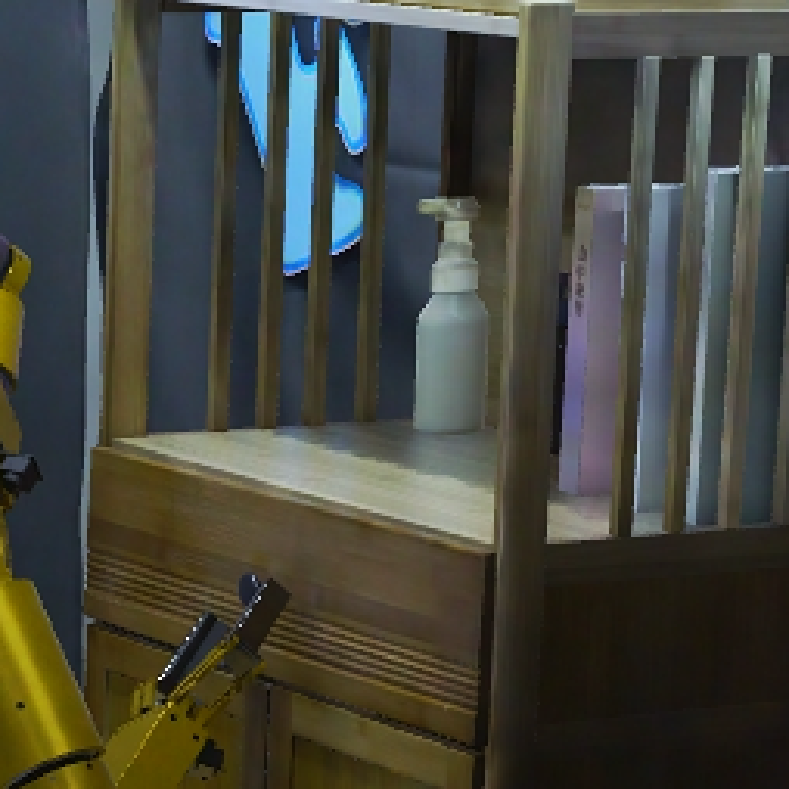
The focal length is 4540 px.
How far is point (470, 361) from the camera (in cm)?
374.3
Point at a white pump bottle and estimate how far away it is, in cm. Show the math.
Position in the image: (458, 327)
Endpoints: (449, 434), (454, 292)
Size in pixels = √((454 − 449)² + (434 − 292)²) = 142 px
Real size ≈ 11.7 cm
Depth = focal length × real size ÷ size in pixels = 4540 × 11.7 ÷ 142 = 374.1 cm
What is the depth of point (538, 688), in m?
3.243
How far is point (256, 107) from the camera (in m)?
4.243
